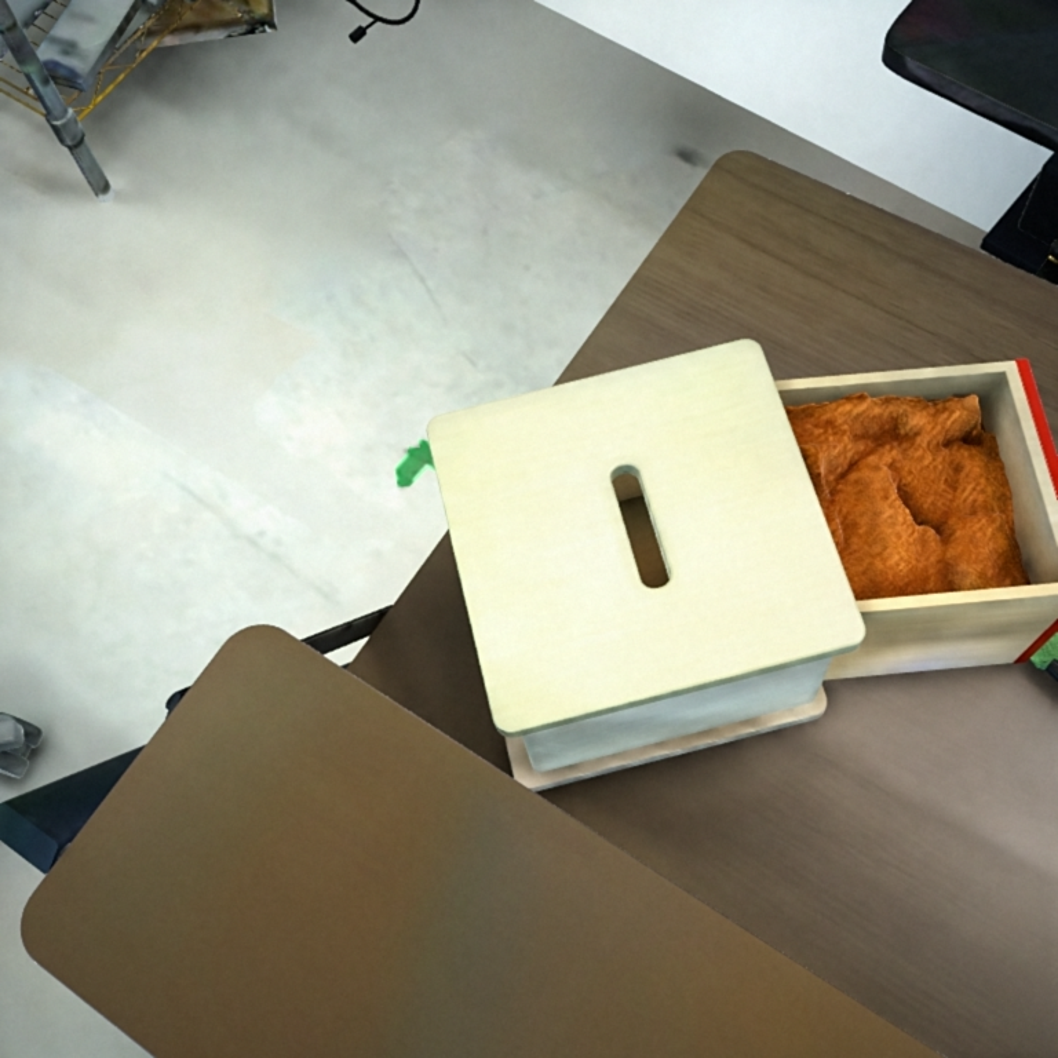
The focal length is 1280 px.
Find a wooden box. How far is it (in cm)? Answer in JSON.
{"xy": [657, 533], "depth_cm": 53.2}
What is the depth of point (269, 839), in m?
0.476
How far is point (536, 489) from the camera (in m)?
0.544
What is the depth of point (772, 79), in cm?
168.9
